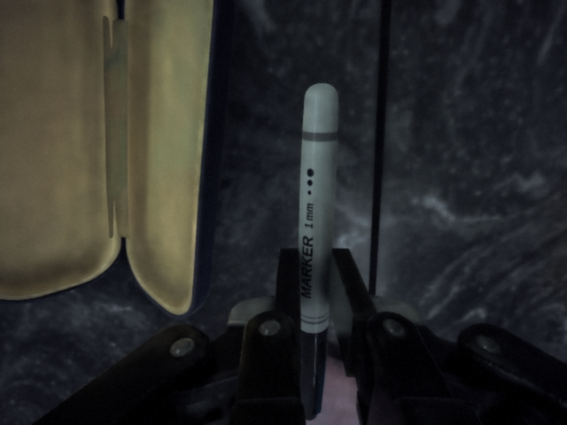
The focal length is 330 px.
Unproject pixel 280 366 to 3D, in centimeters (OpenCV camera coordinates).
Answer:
(-0.1, 3.0, 6.5)

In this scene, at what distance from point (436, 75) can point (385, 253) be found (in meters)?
0.100

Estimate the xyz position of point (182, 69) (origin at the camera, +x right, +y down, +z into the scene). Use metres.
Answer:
(-0.044, -0.062, 0.143)

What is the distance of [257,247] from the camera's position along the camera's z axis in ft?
0.628

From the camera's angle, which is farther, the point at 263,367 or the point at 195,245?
the point at 195,245

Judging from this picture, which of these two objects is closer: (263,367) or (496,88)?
(263,367)

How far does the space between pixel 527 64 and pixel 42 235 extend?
25.4 centimetres

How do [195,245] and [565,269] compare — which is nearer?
[195,245]

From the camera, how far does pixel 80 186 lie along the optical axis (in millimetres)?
166

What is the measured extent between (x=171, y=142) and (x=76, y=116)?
4.5 centimetres

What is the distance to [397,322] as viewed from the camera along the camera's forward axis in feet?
0.246

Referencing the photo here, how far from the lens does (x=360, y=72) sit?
0.161m

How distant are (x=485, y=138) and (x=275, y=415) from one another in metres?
0.179

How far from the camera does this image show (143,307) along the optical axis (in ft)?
0.664

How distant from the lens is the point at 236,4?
148mm

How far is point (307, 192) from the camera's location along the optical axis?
0.103 metres

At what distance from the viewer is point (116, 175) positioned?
0.164 meters
